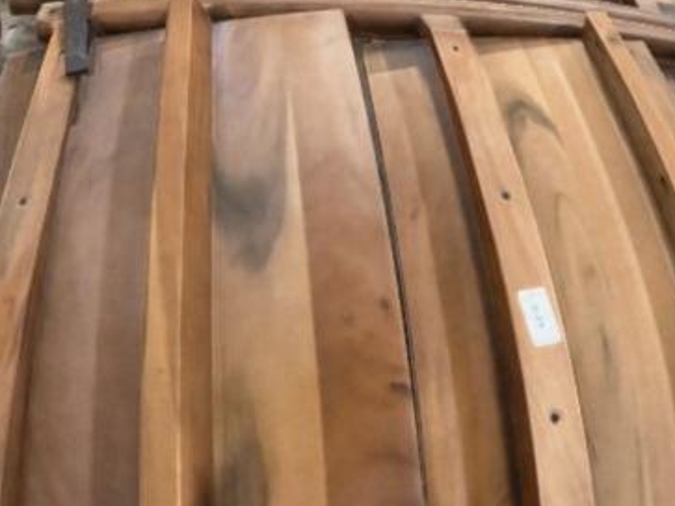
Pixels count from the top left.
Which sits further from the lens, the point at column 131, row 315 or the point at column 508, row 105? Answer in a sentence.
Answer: I think the point at column 508, row 105.
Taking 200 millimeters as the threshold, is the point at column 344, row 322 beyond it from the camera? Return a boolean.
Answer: true
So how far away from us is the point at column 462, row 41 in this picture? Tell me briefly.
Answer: Estimated at 479 millimeters.
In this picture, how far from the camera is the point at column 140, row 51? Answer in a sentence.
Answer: That's 424 millimeters.
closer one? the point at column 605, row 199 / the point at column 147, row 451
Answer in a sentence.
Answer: The point at column 147, row 451 is nearer.
